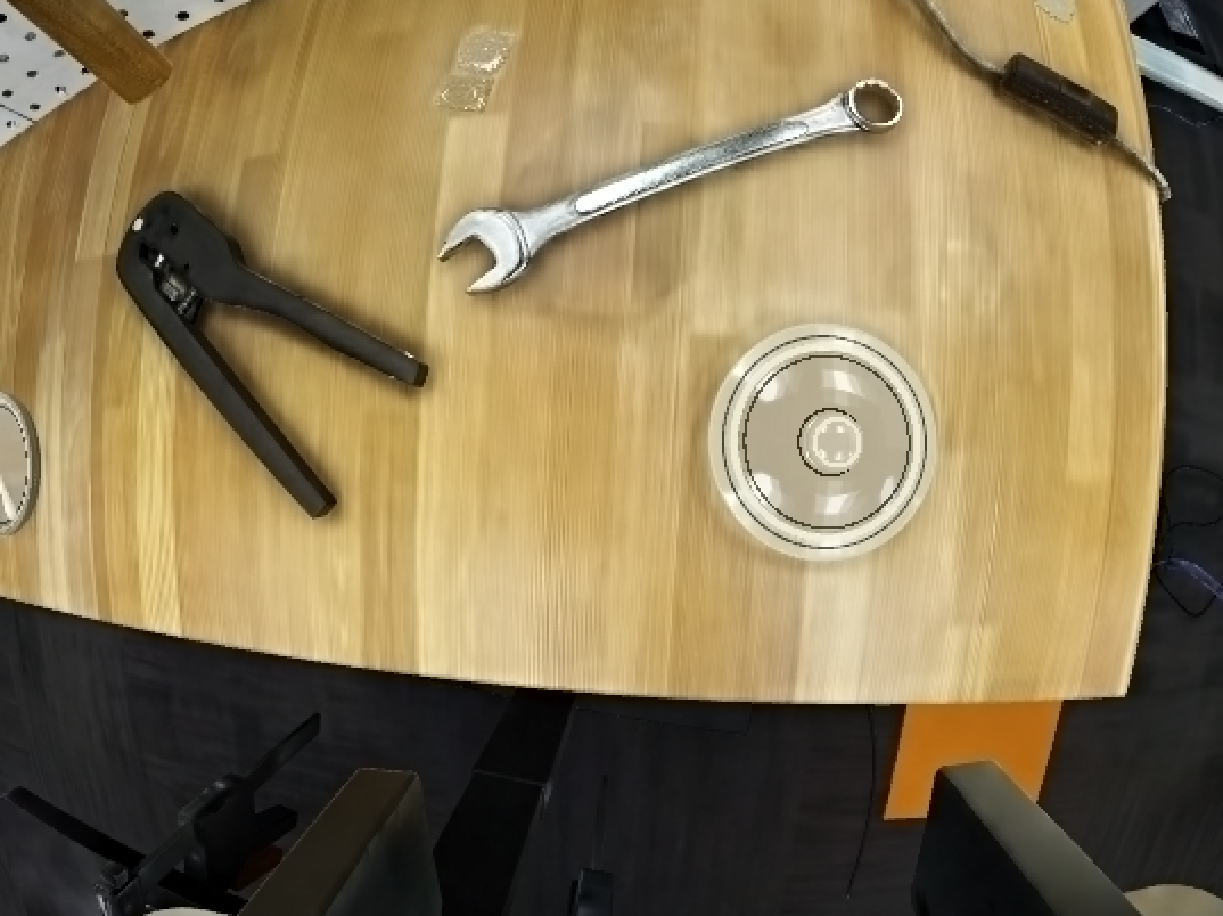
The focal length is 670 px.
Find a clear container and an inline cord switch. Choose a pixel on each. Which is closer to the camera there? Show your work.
Clear container: at (811, 415), depth ≈ 24.4 cm
Inline cord switch: at (1057, 99), depth ≈ 22.0 cm
Comparison: 22.0 < 24.4
Closer to the camera: inline cord switch
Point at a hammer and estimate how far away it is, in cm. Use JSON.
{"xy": [96, 35], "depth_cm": 14.8}
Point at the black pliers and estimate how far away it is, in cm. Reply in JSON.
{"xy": [153, 256], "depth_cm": 24.7}
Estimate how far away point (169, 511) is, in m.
0.268
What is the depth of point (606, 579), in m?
0.267
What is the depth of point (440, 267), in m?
0.253
